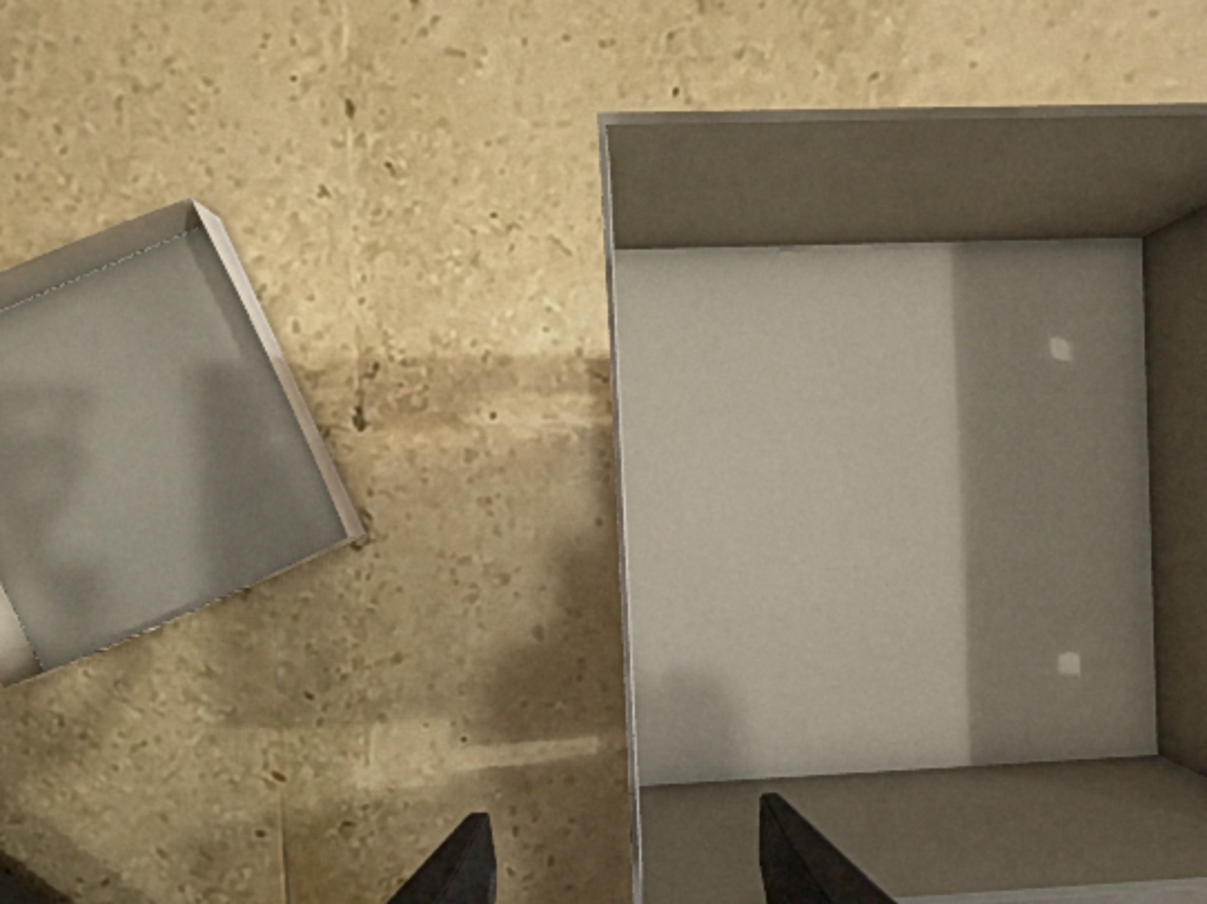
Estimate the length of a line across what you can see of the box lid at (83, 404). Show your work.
True span ≈ 20.7 cm
Edges: (19, 265), (182, 616)
Span in pixels = sqrt((182 - 19)^2 + (616 - 265)^2) = 387 px
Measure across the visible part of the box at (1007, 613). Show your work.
True span ≈ 20.0 cm
Edges: (995, 107), (1014, 901)
Span in pixels = sqrt((1014 - 995)^2 + (901 - 107)^2) = 794 px
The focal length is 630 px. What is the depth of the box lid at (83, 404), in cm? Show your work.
Depth = focal length * true span / span in pixels = 630 * 20.7 / 387 = 33.7 cm
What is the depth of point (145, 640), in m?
0.367
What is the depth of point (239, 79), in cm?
36.0
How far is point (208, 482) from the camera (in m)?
0.365
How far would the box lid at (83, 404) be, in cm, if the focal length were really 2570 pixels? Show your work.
Depth = focal length * true span / span in pixels = 2570 * 20.7 / 387 = 137.5 cm
